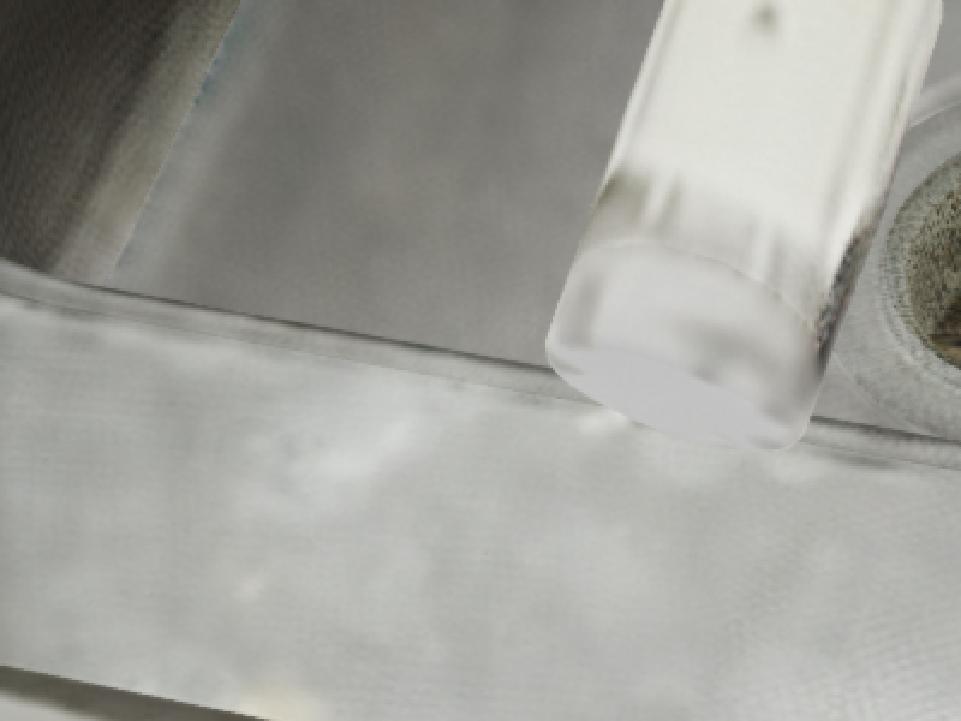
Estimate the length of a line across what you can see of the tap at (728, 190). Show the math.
Actual span ≈ 3.3 cm
Edge pixels: (610, 150), (874, 240)
Span in the image = √((874 − 610)² + (240 − 150)²) = 279 px
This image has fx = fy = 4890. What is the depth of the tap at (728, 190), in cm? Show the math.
Depth = focal length × actual span ÷ span in the image = 4890 × 3.3 ÷ 279 = 57.8 cm
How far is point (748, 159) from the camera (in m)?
0.565
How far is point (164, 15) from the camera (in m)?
1.004
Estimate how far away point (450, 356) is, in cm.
81.2
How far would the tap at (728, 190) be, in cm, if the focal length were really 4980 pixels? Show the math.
Depth = focal length × actual span ÷ span in the image = 4980 × 3.3 ÷ 279 = 58.9 cm
